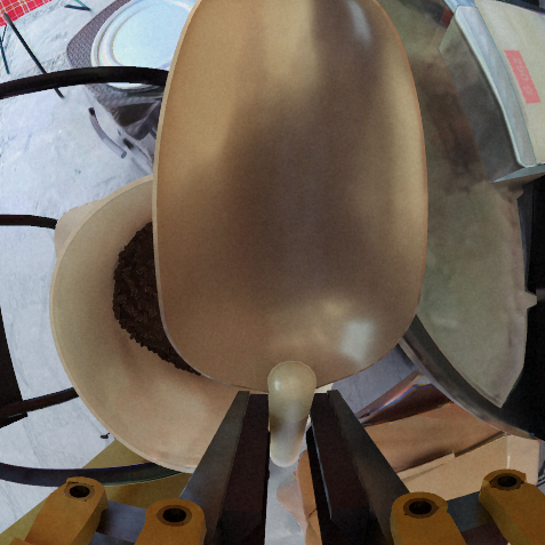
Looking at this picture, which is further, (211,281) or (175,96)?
(211,281)

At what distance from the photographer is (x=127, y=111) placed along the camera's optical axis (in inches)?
18.71

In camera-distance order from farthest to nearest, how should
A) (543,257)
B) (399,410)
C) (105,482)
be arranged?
(399,410)
(105,482)
(543,257)

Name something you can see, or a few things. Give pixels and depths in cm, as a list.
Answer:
- bronze-brown scoop [307, 151]: 8.1 cm

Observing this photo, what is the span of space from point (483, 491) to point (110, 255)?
0.330 m

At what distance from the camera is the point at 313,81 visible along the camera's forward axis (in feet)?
0.226

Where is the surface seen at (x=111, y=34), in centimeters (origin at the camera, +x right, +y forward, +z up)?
(-31.6, 46.2, 43.5)

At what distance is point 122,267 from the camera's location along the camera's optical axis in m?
0.328

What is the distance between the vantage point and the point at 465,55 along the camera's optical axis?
17.4 centimetres

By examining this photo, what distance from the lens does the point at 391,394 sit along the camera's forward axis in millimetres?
445

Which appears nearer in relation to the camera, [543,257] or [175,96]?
[175,96]

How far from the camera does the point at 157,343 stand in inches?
15.21

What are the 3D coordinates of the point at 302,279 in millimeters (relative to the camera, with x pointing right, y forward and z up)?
(9, 103, -2)

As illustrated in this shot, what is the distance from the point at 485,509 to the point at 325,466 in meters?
0.038

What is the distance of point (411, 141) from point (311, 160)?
0.093 feet

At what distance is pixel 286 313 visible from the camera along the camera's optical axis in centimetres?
10.7

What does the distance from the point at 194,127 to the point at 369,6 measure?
0.047m

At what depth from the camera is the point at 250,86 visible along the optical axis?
0.069m
